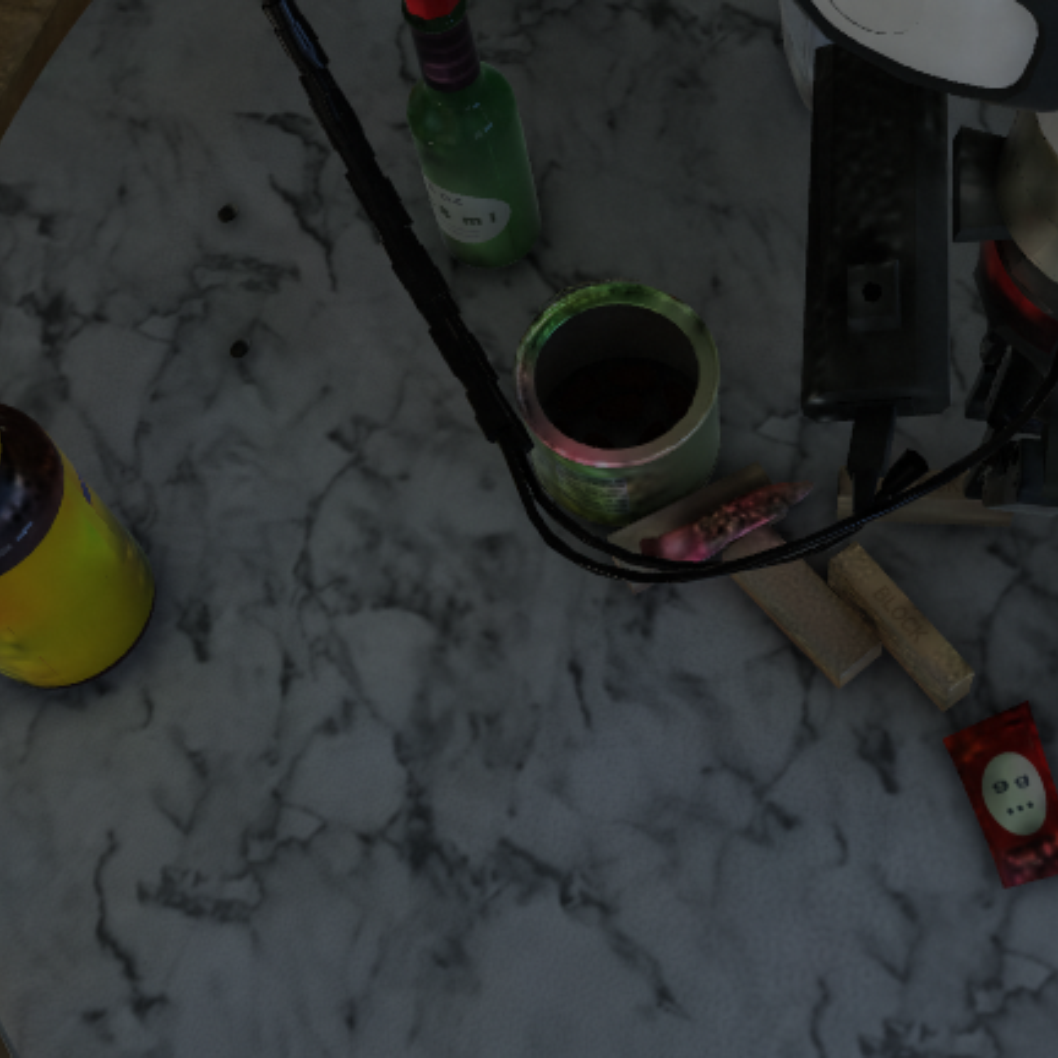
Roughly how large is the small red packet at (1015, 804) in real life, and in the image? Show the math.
True span ≈ 6.8 cm
Edges: (985, 720), (1042, 878)
Apparent span = √((1042 − 985)² + (878 − 720)²) = 168 px
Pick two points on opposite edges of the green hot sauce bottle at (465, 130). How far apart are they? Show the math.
True span ≈ 4.7 cm
Edges: (413, 143), (519, 117)
Apparent span = √((519 − 413)² + (143 − 117)²) = 109 px
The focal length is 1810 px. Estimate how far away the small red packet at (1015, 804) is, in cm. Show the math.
Depth = focal length × true span ÷ apparent span = 1810 × 6.8 ÷ 168 = 73.3 cm
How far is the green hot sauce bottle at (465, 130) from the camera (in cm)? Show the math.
Depth = focal length × true span ÷ apparent span = 1810 × 4.7 ÷ 109 = 78.0 cm
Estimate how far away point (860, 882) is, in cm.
72.7
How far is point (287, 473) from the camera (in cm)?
82.6
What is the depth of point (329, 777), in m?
0.762
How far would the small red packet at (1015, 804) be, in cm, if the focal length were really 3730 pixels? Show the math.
Depth = focal length × true span ÷ apparent span = 3730 × 6.8 ÷ 168 = 151.0 cm
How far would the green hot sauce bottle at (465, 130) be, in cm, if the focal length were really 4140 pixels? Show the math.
Depth = focal length × true span ÷ apparent span = 4140 × 4.7 ÷ 109 = 178.5 cm
